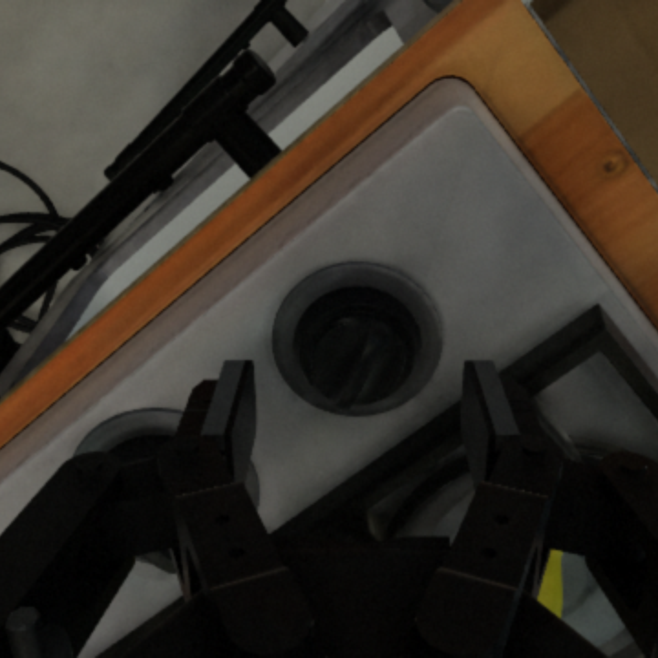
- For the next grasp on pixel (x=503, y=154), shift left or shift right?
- right
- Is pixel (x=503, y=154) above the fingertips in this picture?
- yes
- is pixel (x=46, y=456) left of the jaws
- yes
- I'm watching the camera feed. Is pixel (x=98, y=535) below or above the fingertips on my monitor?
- below
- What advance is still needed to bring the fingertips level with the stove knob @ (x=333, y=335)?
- 1.8 centimetres
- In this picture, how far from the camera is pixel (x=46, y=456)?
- 25.1 centimetres
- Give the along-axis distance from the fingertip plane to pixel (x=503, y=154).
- 3.2 centimetres
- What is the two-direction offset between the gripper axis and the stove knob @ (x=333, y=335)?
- 0.7 centimetres left / 0.9 centimetres up
